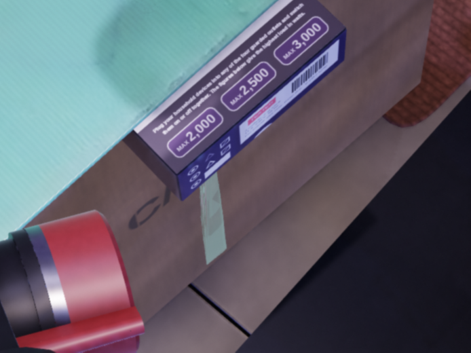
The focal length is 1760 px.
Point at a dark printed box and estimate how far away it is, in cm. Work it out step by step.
Pixel: (300, 42)
Edges: (152, 171), (330, 12)
Span in pixels = √((330 - 152)² + (171 - 12)²) = 239 px
Real span ≈ 14.2 cm
Distance = focal length · real span / span in pixels = 1760 · 14.2 / 239 = 104.6 cm
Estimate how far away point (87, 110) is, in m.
1.030
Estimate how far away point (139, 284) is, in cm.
151.0
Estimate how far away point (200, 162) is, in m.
1.029
